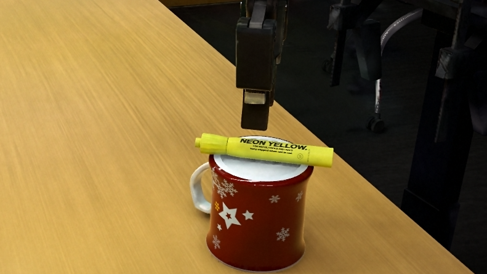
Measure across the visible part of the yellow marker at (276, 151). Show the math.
True size ~ 9.1 cm
Opposite edges: (226, 146), (333, 158)
Size in the image = sqrt((333 - 226)**2 + (158 - 146)**2) = 108 px
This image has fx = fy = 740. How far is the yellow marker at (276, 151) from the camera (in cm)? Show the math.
Distance from the camera = focal length * true size / size in the image = 740 * 9.1 / 108 = 62.4 cm
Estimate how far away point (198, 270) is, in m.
0.659
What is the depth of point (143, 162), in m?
0.837
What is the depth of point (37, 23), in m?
1.289
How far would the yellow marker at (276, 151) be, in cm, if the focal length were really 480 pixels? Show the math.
Distance from the camera = focal length * true size / size in the image = 480 * 9.1 / 108 = 40.4 cm
